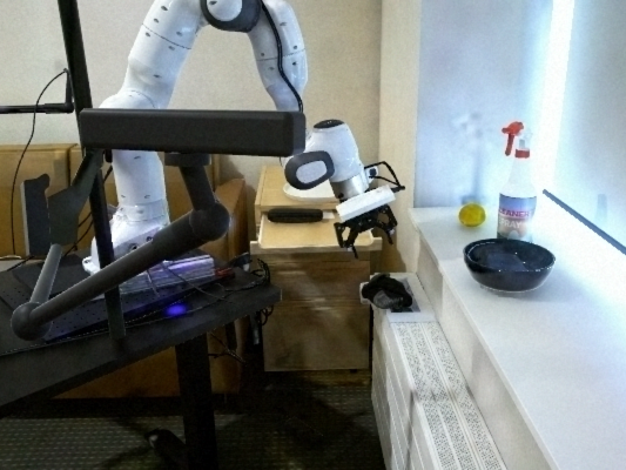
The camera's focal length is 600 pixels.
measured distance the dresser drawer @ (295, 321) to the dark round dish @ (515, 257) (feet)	3.2
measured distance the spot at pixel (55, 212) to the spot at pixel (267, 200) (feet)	3.6
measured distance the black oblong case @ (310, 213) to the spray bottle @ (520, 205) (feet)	2.4
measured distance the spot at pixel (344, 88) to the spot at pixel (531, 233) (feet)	4.0
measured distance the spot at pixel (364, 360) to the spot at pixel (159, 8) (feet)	4.8
